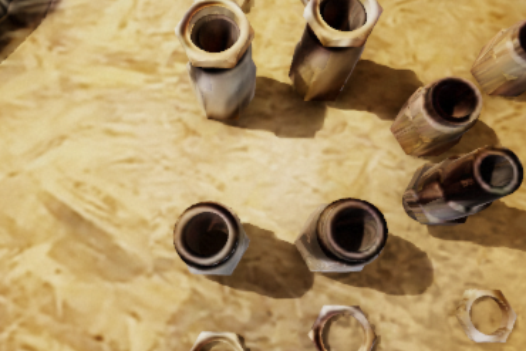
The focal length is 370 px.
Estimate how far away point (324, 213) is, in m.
0.131
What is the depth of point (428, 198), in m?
0.144
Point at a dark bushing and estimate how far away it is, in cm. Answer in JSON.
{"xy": [449, 182], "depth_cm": 13.2}
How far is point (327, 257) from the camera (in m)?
0.130
